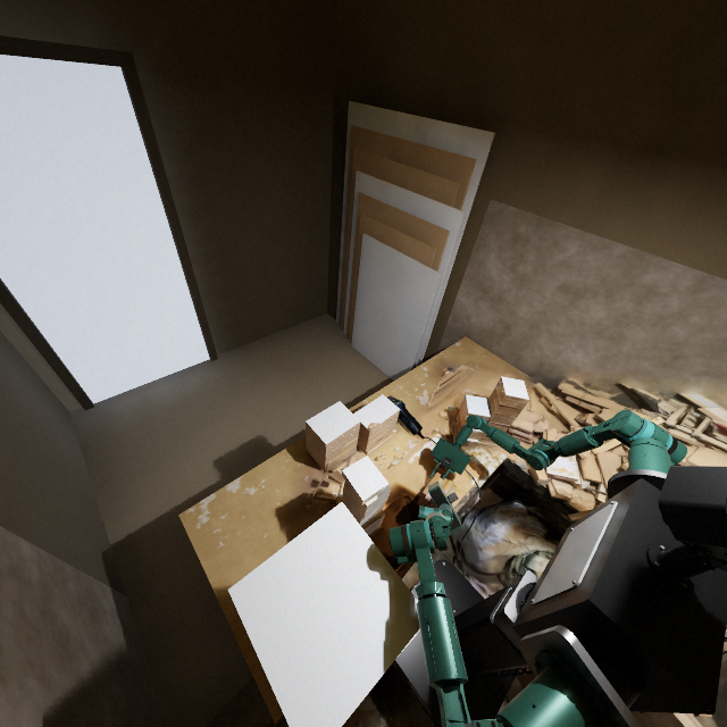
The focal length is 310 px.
[INFO] the spot at 398,173/the rectangular block at 372,481 farther from lens: the spot at 398,173
[INFO] the spot at 499,269/the spot at 275,686 farther from lens: the spot at 499,269
[INFO] the spot at 461,144/the spot at 712,432 farther from lens: the spot at 461,144
[INFO] Euclidean the spot at 275,686–the rectangular block at 372,481: 0.53 metres
[INFO] the spot at 716,691 camera range: 0.43 metres
[INFO] Euclidean the spot at 499,269–the spot at 675,479: 1.70 metres
